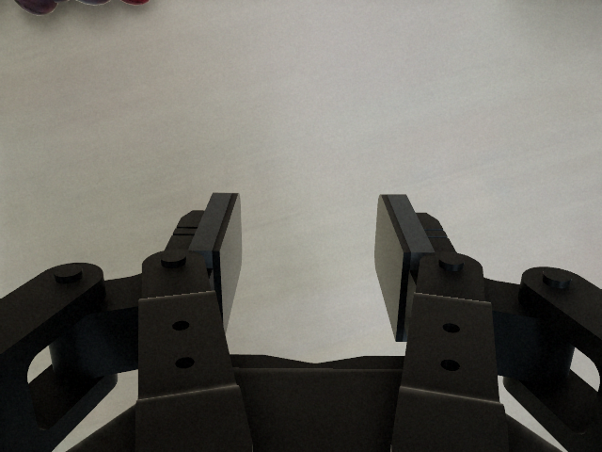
greater camera distance (the point at x=385, y=118, the point at x=25, y=317):
point at x=385, y=118
the point at x=491, y=202 z-depth (cm):
30.2
the point at x=388, y=384 z-depth (cm):
8.5
camera depth of the point at x=516, y=25 (cm):
27.0
viewer distance to the point at x=134, y=400 (cm):
32.4
estimated depth of the point at x=318, y=148 (cm):
28.2
distance from the point at x=25, y=317 to the point at x=385, y=118 (cm):
21.1
